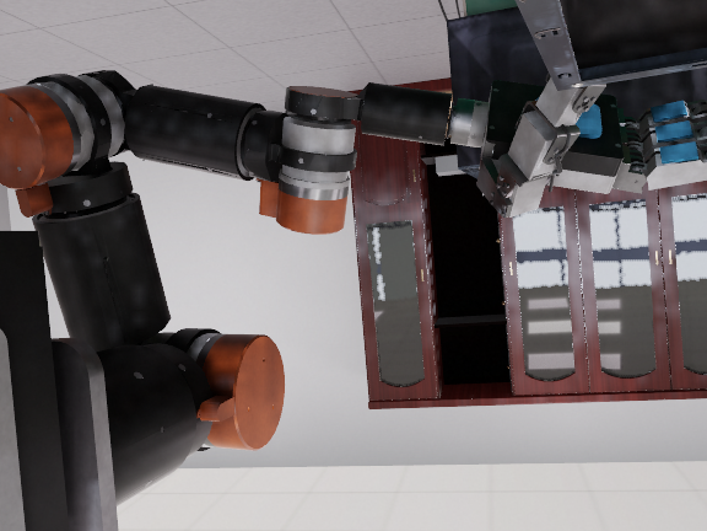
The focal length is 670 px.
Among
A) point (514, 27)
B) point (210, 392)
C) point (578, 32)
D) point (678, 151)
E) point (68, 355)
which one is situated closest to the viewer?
point (578, 32)

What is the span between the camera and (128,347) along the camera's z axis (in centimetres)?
62.0

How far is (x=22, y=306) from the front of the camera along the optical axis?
406 mm

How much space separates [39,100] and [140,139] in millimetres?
99

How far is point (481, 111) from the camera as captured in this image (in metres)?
0.589

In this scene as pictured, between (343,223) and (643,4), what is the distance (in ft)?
1.122

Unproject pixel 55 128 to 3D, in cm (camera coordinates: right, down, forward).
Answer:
(-26.5, -12.2, 59.2)

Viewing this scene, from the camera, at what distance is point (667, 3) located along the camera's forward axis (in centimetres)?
37.9

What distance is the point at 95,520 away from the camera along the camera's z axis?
0.452 metres

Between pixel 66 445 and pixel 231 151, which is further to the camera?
pixel 231 151

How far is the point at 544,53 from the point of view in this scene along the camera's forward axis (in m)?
0.318

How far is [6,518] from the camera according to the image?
37.9cm

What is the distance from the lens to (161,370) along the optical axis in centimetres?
59.9

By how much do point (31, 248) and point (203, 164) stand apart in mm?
259

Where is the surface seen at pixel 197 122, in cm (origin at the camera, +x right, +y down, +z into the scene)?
(-14.9, -13.7, 63.6)

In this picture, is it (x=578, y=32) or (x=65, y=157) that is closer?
(x=578, y=32)

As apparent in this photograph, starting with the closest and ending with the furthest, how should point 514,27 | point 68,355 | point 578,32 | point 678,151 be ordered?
1. point 578,32
2. point 68,355
3. point 678,151
4. point 514,27

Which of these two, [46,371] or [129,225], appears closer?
[46,371]

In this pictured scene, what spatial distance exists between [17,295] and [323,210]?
0.295 metres

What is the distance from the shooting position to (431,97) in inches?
23.39

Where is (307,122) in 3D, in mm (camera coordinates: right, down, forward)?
(-43, -134, 625)

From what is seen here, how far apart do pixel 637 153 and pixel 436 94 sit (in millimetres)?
182
